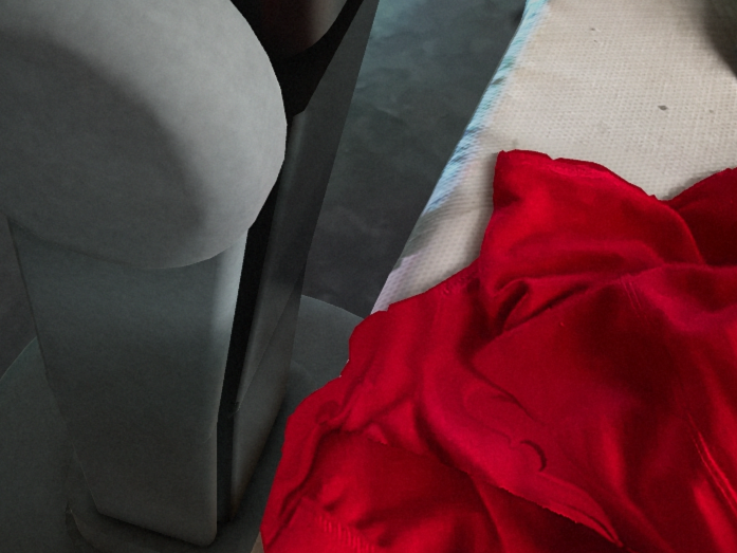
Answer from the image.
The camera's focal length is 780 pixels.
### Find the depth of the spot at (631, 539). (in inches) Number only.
11.7

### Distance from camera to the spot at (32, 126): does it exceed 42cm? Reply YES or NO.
NO

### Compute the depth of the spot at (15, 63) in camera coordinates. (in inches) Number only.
9.6

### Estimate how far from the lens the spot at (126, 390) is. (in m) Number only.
0.503

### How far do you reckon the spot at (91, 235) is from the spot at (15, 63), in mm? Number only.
81

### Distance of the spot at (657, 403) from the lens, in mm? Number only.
334

